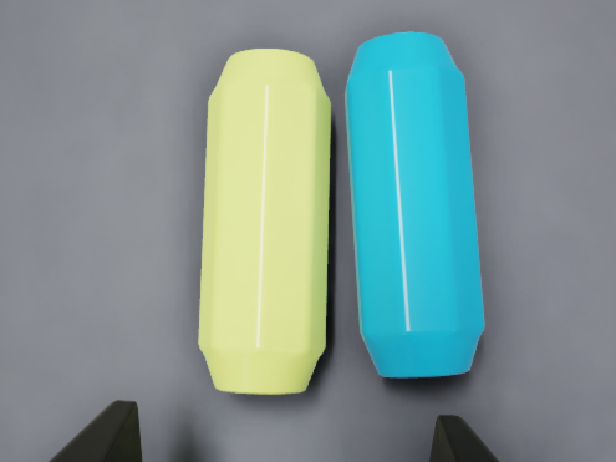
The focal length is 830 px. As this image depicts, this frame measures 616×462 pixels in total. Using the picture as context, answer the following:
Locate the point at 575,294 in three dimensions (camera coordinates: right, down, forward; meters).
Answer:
(0.044, 0.011, 0.137)

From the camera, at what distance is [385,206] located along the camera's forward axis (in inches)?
4.72

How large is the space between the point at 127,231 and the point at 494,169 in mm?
62

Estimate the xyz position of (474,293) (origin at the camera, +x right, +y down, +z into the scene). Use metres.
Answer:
(0.024, 0.009, 0.121)

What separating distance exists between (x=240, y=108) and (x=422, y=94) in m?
0.027

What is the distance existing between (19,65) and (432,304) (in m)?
0.080

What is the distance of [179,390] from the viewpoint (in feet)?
0.442

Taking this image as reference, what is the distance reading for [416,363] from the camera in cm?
11.8

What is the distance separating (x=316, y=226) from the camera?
0.123m

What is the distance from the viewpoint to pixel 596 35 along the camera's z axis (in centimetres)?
14.2

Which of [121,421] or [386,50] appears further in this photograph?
[386,50]

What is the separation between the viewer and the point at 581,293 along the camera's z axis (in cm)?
13.7

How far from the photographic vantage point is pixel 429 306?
0.117 m

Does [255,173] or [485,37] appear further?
[485,37]

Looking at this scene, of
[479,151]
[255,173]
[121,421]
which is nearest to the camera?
[121,421]

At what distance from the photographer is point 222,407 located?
0.135 m
